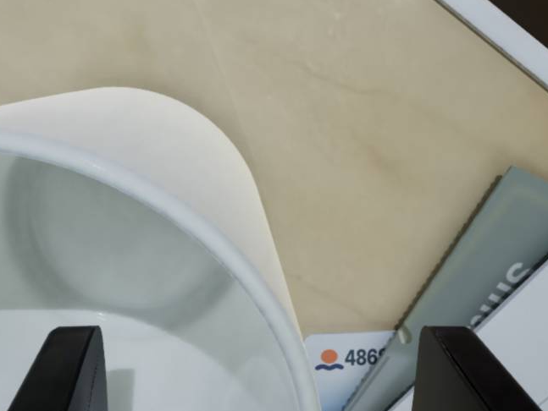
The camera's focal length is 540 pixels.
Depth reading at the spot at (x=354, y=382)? 19.0 cm
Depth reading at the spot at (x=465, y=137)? 16.6 cm
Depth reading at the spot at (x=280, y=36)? 15.3 cm
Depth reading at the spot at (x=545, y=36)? 50.7 cm
